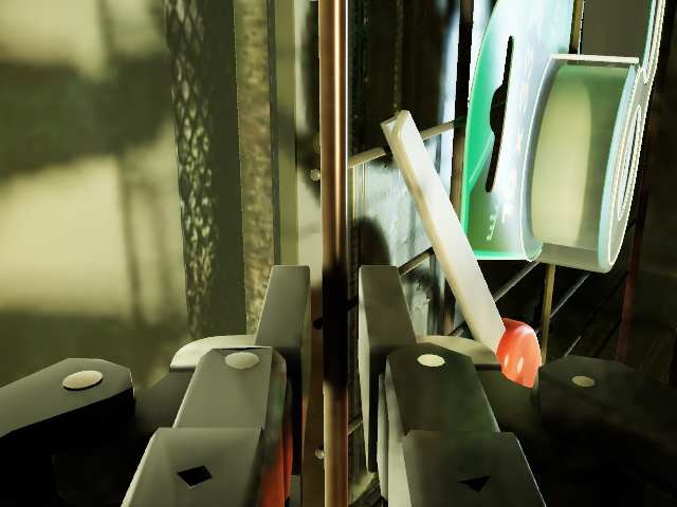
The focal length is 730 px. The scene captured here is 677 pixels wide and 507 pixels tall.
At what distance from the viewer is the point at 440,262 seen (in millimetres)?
158

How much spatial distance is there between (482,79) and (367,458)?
0.279 ft

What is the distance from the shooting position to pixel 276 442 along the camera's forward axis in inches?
3.20

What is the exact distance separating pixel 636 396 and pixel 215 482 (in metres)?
0.05

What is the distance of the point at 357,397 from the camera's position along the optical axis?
0.992ft

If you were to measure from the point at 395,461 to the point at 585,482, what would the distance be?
0.03 metres

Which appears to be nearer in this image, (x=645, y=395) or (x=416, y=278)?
(x=645, y=395)

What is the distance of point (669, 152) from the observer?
46.4cm

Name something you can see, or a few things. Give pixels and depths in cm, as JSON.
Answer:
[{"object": "oven wire rack", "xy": [329, 68], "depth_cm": 11.1}]

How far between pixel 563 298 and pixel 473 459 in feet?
0.70

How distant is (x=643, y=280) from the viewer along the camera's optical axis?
488mm

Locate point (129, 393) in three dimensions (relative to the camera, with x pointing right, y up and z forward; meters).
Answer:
(-0.025, -0.017, 0.089)

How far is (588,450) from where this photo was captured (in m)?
0.09

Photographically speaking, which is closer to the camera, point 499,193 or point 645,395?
point 645,395

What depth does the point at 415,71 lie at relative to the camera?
302 mm

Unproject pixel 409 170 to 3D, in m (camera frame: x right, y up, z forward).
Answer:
(0.013, 0.015, 0.133)

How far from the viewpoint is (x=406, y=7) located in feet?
0.94
